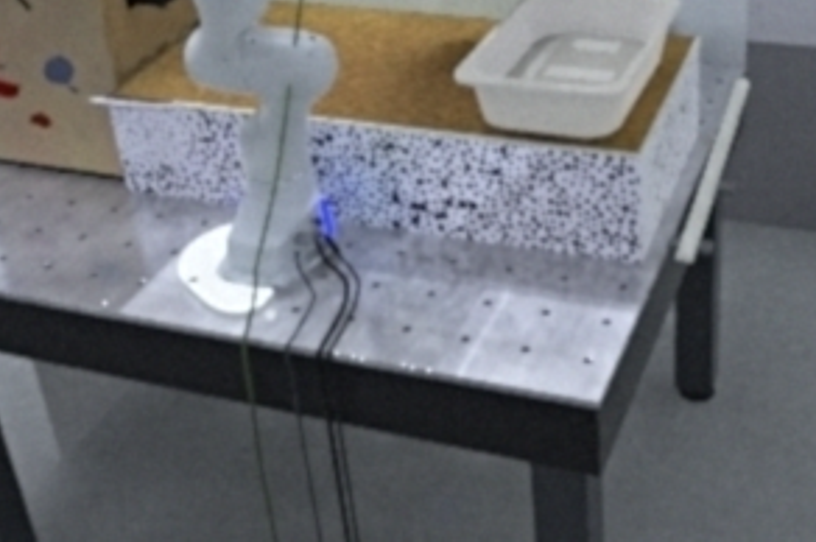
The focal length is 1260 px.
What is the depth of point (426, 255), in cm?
210.6
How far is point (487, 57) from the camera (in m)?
2.121
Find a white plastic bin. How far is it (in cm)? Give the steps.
Pixel: (593, 54)
Endpoints: (470, 53), (653, 67)
Size in pixels = sqrt((653 - 470)^2 + (67 - 53)^2) = 184 px
Actual size ≈ 31.1 cm
Depth = focal length * actual size / size in pixels = 1260 * 31.1 / 184 = 213.0 cm
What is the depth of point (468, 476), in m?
2.816
